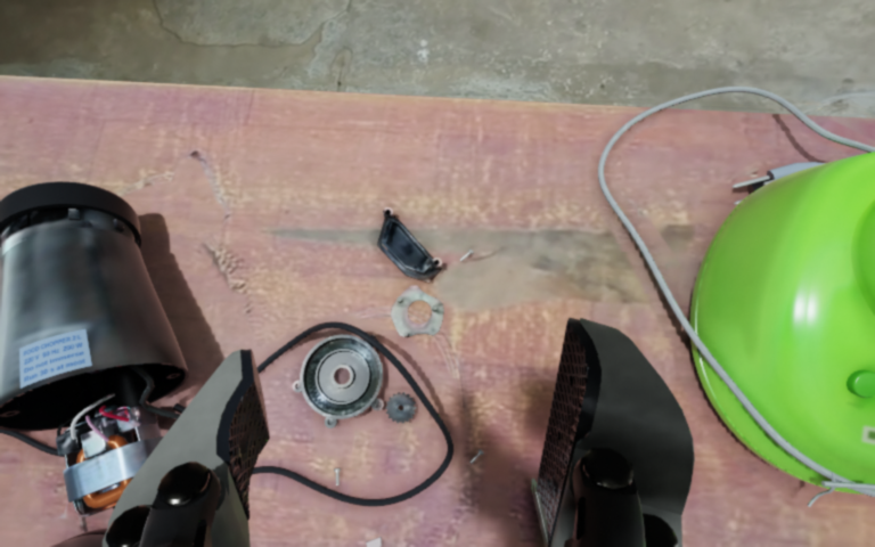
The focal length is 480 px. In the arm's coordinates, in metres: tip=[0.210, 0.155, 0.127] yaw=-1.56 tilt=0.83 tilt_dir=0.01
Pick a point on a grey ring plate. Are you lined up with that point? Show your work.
Grey ring plate: pixel (400, 323)
Spot straight below the gripper: (428, 375)
Error right in the picture ≈ -0.021 m
Error up in the picture ≈ 0.038 m
Picture right, in the arm's axes = (cos(yaw), sin(yaw)) = (cos(-1.56), sin(-1.56)) = (0.011, -1.000)
Picture up, in the arm's axes = (-sin(yaw), cos(yaw)) = (1.000, 0.011)
Move = error right × picture right + error up × picture up = -0.021 × (0.011, -1.000) + 0.038 × (1.000, 0.011) = (0.038, 0.021) m
New position = tip + move = (0.210, 0.155) + (0.038, 0.021) = (0.248, 0.176) m
Distance to move = √(0.038² + 0.021²) = 0.043 m
Lined up (within 0.02 m)? 0.043 ≥ 0.02, so no
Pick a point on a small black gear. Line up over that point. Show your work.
Small black gear: pixel (402, 416)
Spot straight below the gripper: (428, 375)
Error right in the picture ≈ -0.017 m
Error up in the picture ≈ -0.028 m
Picture right, in the arm's axes = (cos(yaw), sin(yaw)) = (cos(-1.56), sin(-1.56)) = (0.011, -1.000)
Picture up, in the arm's axes = (-sin(yaw), cos(yaw)) = (1.000, 0.011)
Move = error right × picture right + error up × picture up = -0.017 × (0.011, -1.000) + (-0.028) × (1.000, 0.011) = (-0.028, 0.017) m
New position = tip + move = (0.210, 0.155) + (-0.028, 0.017) = (0.182, 0.172) m
Distance to move = √((-0.028)² + 0.017²) = 0.033 m
Lined up already (within 0.02 m)? 0.033 ≥ 0.02, so no
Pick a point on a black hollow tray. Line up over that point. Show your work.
Black hollow tray: pixel (422, 262)
Spot straight below the gripper: (428, 375)
Error right in the picture ≈ -0.005 m
Error up in the picture ≈ 0.083 m
Picture right, in the arm's axes = (cos(yaw), sin(yaw)) = (cos(-1.56), sin(-1.56)) = (0.011, -1.000)
Picture up, in the arm's axes = (-sin(yaw), cos(yaw)) = (1.000, 0.011)
Move = error right × picture right + error up × picture up = -0.005 × (0.011, -1.000) + 0.083 × (1.000, 0.011) = (0.083, 0.006) m
New position = tip + move = (0.210, 0.155) + (0.083, 0.006) = (0.293, 0.161) m
Distance to move = √(0.083² + 0.006²) = 0.083 m
Lined up already (within 0.02 m)? 0.083 ≥ 0.02, so no
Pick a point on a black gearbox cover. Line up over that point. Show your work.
Black gearbox cover: pixel (321, 392)
Spot straight below the gripper: (428, 375)
Error right in the picture ≈ -0.074 m
Error up in the picture ≈ -0.012 m
Picture right, in the arm's axes = (cos(yaw), sin(yaw)) = (cos(-1.56), sin(-1.56)) = (0.011, -1.000)
Picture up, in the arm's axes = (-sin(yaw), cos(yaw)) = (1.000, 0.011)
Move = error right × picture right + error up × picture up = -0.074 × (0.011, -1.000) + (-0.012) × (1.000, 0.011) = (-0.013, 0.074) m
New position = tip + move = (0.210, 0.155) + (-0.013, 0.074) = (0.197, 0.229) m
Distance to move = √((-0.013)² + 0.074²) = 0.075 m
Lined up already (within 0.02 m)? 0.075 ≥ 0.02, so no
